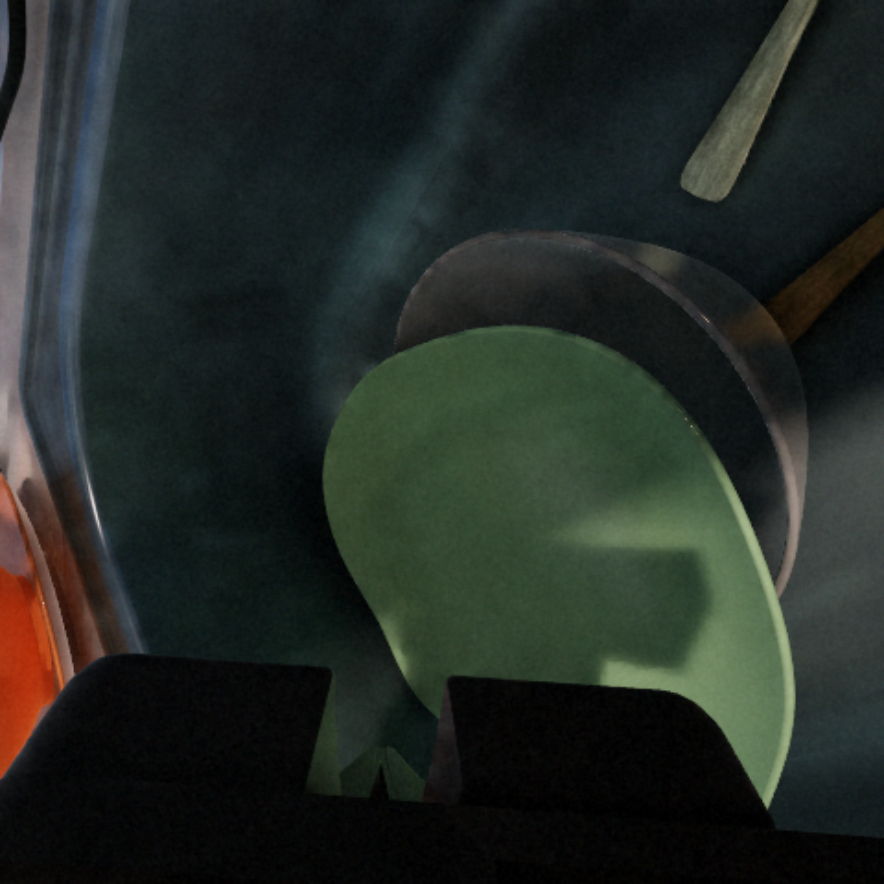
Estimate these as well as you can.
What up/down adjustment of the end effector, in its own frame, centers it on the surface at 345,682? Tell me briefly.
Move 122 mm down.

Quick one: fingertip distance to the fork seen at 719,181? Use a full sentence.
Measured from the fingertips, the fork seen at 719,181 is 232 mm away.

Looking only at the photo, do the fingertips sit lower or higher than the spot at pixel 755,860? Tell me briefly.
In the photo, the fingertips appear higher than the spot at pixel 755,860.

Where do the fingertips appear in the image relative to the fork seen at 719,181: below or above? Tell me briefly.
In the image, the fingertips are below the fork seen at 719,181.

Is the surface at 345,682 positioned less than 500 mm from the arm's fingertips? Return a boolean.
true

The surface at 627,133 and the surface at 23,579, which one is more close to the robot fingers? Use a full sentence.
The hand is nearer to either the surface at 627,133 or the surface at 23,579, and that one is the surface at 627,133.

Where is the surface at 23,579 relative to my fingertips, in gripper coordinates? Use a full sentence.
The gripper should go 259 mm to the left, 127 mm down and 235 mm forward.

